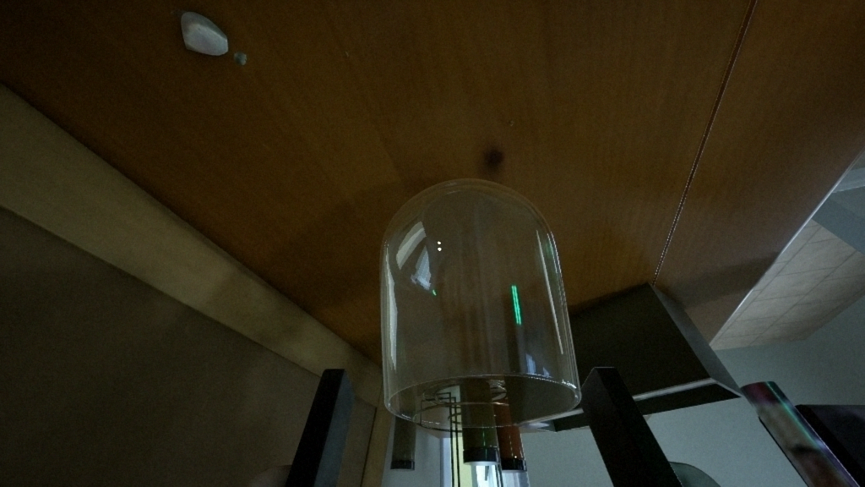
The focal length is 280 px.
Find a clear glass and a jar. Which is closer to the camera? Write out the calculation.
Clear glass: at (449, 317), depth ≈ 8.7 cm
Jar: at (399, 445), depth ≈ 49.2 cm
Depths: 8.7 < 49.2
Closer: clear glass
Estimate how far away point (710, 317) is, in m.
0.272
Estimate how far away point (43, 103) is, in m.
0.131
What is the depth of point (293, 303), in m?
0.253
